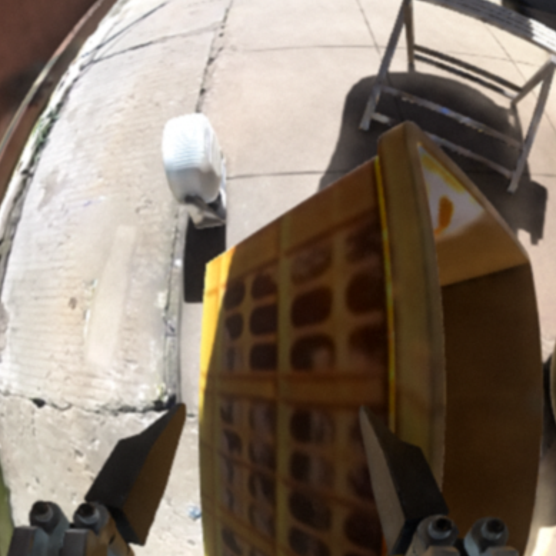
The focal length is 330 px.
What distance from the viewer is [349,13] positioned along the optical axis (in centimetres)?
88.9

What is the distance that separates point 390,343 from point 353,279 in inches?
1.80

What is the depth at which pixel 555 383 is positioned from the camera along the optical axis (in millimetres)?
404

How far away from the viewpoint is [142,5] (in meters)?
1.12

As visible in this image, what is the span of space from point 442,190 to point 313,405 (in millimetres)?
179

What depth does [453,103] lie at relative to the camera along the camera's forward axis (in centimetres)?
70.8

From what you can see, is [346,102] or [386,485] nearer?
[386,485]

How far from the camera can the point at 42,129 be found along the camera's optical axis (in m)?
0.85

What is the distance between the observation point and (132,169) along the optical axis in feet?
2.44

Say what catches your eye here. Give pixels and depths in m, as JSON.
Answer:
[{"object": "small white appliance", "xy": [196, 170], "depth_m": 0.501}, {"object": "slatted seat", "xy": [482, 10], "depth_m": 0.428}]

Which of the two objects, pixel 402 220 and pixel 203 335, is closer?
pixel 402 220

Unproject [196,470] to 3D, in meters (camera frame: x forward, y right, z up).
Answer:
(0.549, -0.160, -0.373)

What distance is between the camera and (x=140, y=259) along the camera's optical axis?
662mm

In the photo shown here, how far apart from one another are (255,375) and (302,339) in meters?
0.07

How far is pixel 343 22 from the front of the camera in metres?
0.87

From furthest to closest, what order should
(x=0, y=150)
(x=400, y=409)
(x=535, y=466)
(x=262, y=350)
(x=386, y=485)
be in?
(x=0, y=150) → (x=535, y=466) → (x=262, y=350) → (x=400, y=409) → (x=386, y=485)

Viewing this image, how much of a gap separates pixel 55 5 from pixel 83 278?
129.2 centimetres

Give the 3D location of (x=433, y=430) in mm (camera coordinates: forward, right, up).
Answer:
(121, 67, -67)
